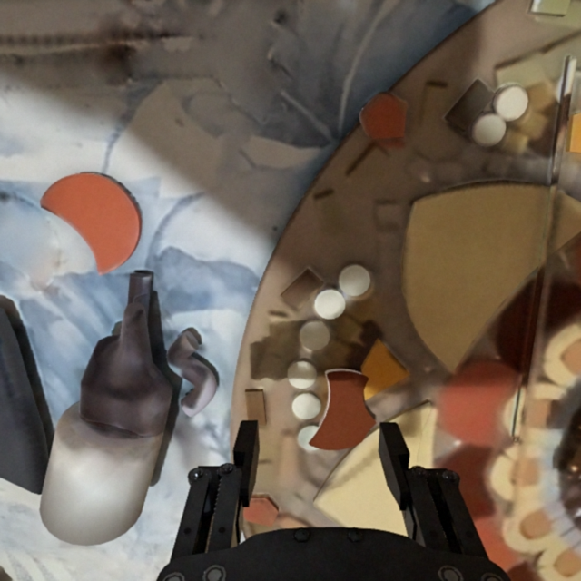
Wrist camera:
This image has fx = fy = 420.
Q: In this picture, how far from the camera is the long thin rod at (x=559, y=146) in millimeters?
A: The depth is 187 mm.
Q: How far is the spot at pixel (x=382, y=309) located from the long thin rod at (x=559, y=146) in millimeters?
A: Close to 107 mm.
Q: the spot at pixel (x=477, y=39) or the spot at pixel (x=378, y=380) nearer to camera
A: It looks like the spot at pixel (x=477, y=39) is nearer.
